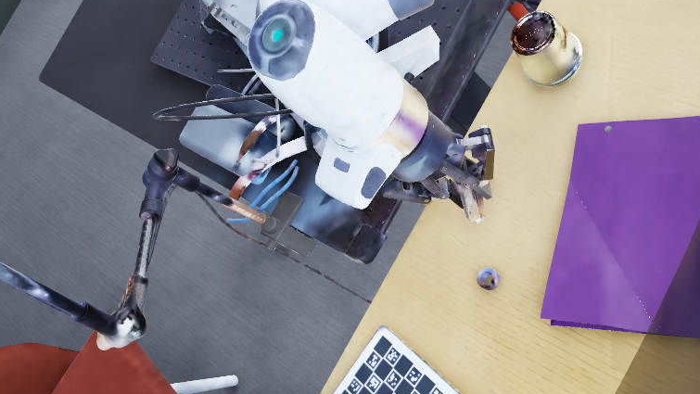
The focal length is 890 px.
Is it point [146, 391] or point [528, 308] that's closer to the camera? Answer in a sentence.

Point [528, 308] is closer.

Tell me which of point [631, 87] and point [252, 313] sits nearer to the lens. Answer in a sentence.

Point [631, 87] is nearer the lens.

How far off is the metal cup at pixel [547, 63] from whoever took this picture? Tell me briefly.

39.8 inches, roughly.

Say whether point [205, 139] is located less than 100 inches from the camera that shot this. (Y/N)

Y

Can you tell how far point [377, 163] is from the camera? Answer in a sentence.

The depth is 32.3 inches.

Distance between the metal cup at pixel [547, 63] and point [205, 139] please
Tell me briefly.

About 20.4 inches, straight-line.

